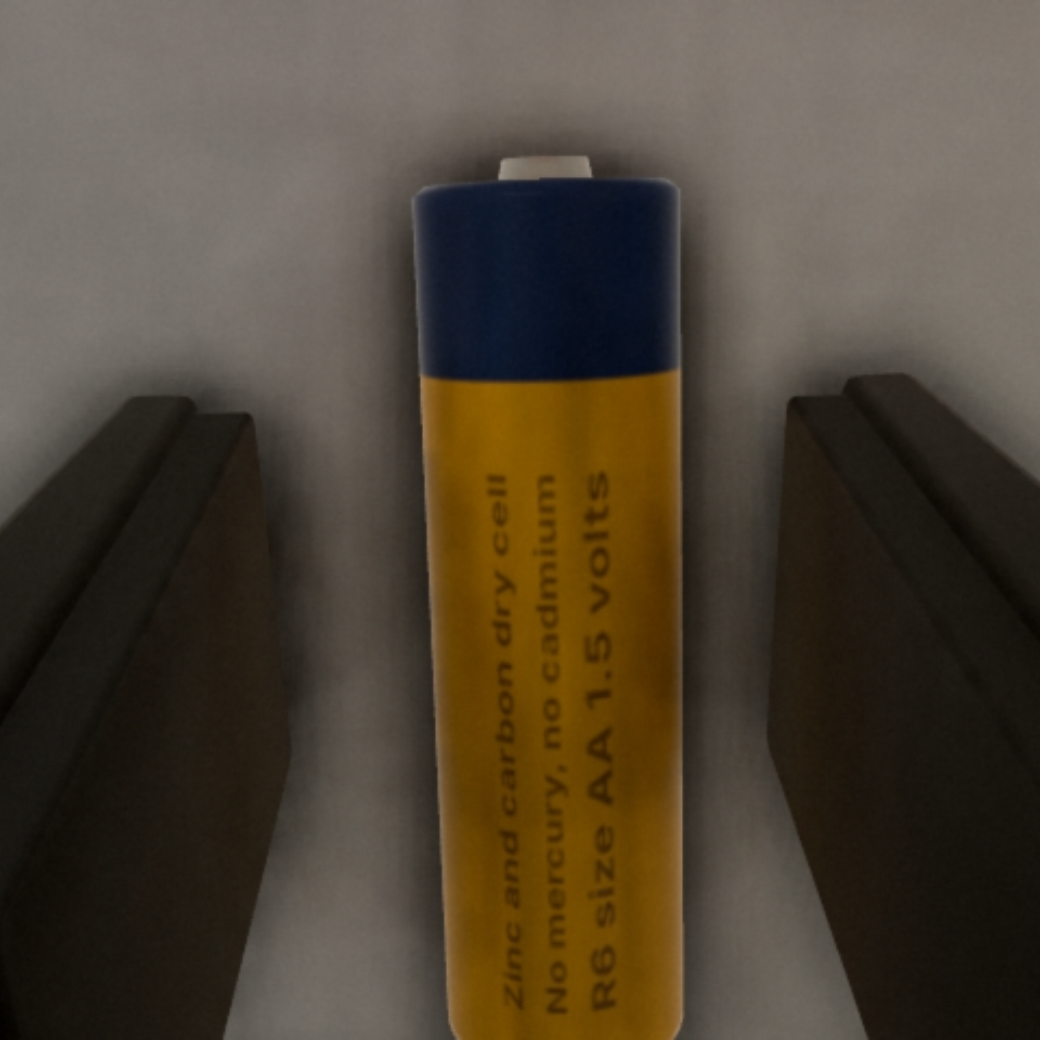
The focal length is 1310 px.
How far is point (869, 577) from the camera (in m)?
0.055
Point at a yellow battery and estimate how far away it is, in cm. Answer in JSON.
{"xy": [525, 443], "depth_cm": 6.5}
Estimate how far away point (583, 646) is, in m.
0.067
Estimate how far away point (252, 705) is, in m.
0.068
